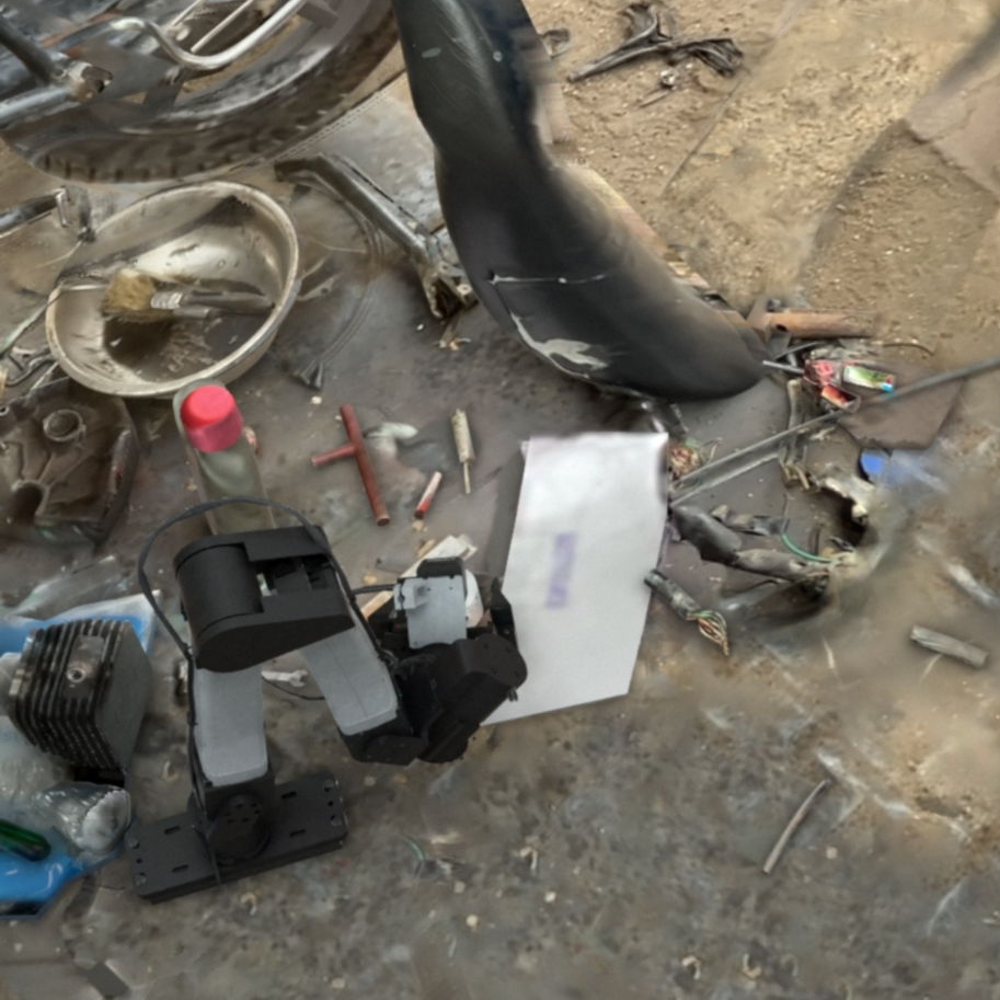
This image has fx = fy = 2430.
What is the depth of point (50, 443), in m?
2.48
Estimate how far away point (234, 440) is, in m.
2.21
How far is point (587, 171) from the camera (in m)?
2.33
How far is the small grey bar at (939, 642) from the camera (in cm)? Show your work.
Actual span ≈ 7.4 cm
Edge pixels: (911, 632), (986, 660)
Apparent span = √((986 − 911)² + (660 − 632)²) = 80 px
Depth = focal length × actual span / apparent span = 2430 × 7.4 / 80 = 224.8 cm
